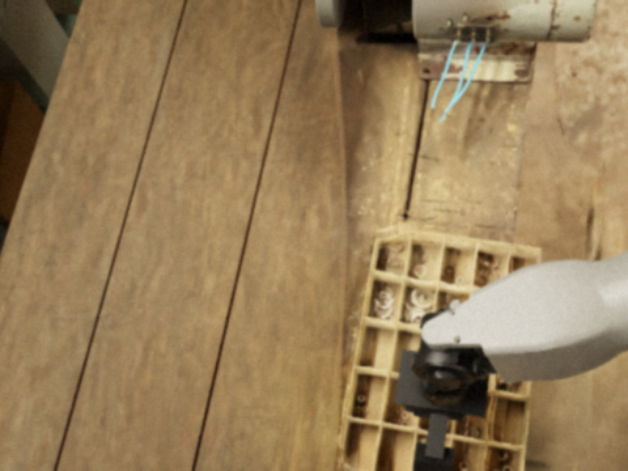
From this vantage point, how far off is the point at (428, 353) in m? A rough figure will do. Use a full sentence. The point at (428, 353) has a depth from the camera of 0.9m.
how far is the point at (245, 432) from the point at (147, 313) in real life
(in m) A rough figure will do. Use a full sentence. The segment joining the point at (147, 313) and the point at (245, 432) has a length of 0.2m.
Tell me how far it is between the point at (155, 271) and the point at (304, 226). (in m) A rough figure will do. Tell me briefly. Straight-line distance, the point at (155, 271) to the point at (304, 226): 0.2m.
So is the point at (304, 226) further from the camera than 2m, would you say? no
